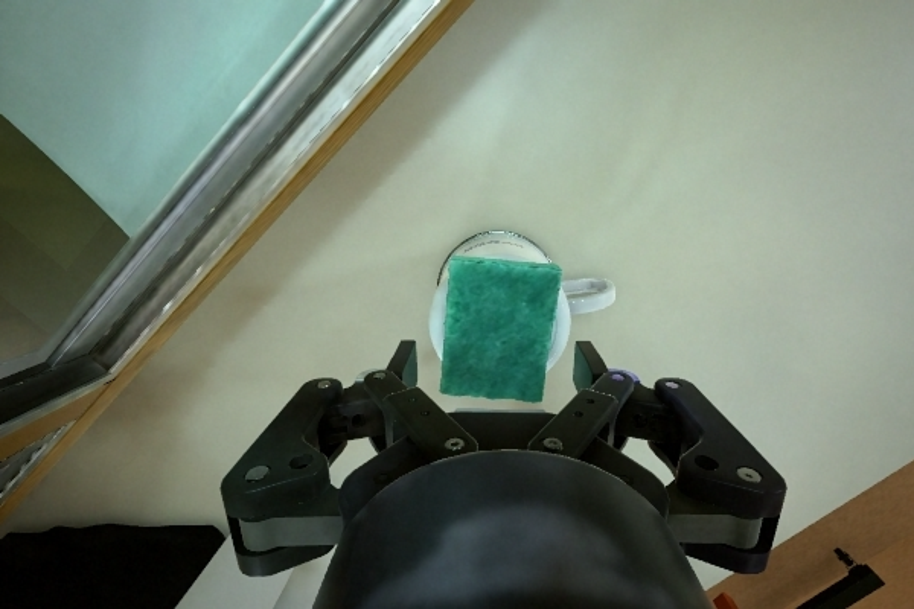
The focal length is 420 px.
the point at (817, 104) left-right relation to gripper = right
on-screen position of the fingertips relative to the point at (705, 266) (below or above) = below
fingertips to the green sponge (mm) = 6 to the left, 18 up and 21 forward
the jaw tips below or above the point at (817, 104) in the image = below
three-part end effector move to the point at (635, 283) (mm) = 114 to the right, 5 up and 127 forward
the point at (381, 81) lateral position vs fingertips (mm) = 56 to the left
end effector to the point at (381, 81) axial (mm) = 28
